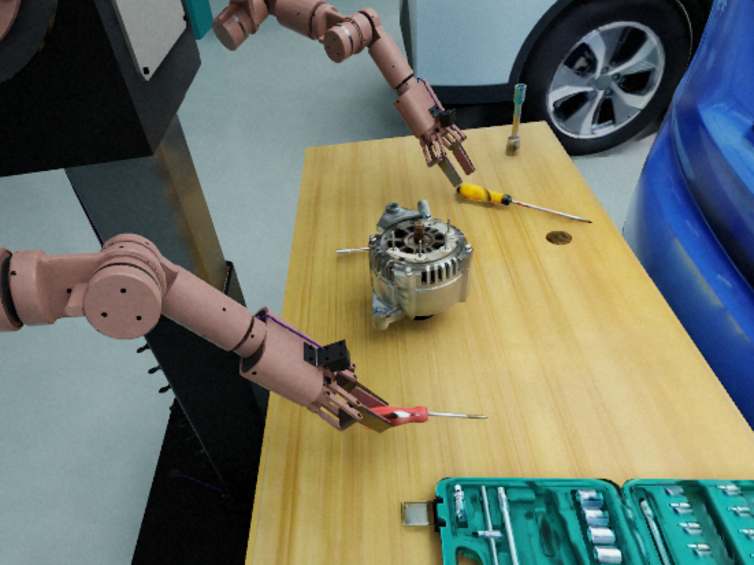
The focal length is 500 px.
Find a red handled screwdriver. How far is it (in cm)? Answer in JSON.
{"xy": [393, 415], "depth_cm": 61.0}
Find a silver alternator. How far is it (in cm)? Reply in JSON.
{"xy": [424, 241], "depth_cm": 73.1}
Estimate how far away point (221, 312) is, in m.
0.478
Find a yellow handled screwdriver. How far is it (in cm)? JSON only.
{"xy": [485, 194], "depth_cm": 100.0}
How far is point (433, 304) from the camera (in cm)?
73.0
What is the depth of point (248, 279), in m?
2.316
